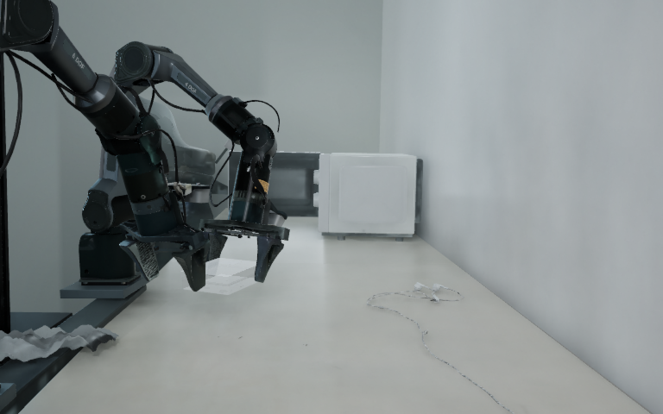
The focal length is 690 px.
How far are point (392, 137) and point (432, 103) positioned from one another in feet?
2.771

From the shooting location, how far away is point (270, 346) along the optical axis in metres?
0.998

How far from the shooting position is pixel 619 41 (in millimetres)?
863

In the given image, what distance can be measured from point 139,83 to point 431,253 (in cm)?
96.3

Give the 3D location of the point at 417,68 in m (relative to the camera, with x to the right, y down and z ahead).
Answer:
(0.287, -0.463, 2.302)

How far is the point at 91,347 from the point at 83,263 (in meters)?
0.358

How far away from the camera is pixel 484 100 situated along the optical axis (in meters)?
1.475

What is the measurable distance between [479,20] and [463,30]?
15.0cm

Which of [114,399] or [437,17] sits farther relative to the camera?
[437,17]

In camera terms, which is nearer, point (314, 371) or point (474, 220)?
point (314, 371)

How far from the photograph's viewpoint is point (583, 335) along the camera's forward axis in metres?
0.959

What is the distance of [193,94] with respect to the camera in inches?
46.40

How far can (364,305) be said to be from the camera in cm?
125.9

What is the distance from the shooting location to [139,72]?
1.169 m

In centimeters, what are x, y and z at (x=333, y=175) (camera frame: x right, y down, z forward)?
(0.6, -9.4, 204.9)

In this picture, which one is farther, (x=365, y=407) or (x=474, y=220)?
(x=474, y=220)

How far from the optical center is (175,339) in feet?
3.361
